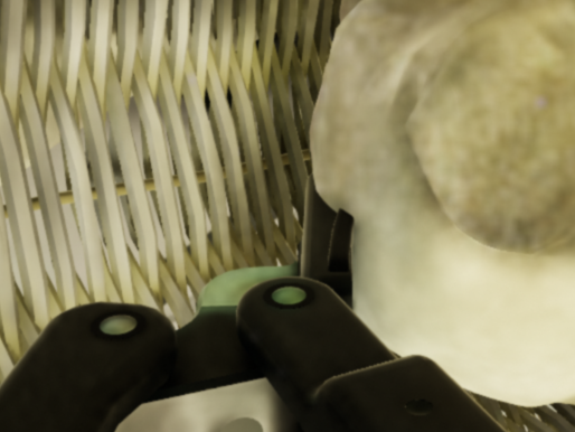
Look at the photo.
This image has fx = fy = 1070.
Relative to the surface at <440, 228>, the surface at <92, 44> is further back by 51 mm.
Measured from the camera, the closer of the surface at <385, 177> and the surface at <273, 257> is the surface at <385, 177>.
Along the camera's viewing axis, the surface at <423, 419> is 93 mm out.
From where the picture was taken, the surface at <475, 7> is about 138 mm away.
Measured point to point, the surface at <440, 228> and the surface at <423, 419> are 44 mm apart.
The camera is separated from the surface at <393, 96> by 138 mm.
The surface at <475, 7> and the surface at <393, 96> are 16 mm apart.
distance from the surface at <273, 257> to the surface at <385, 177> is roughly 79 mm
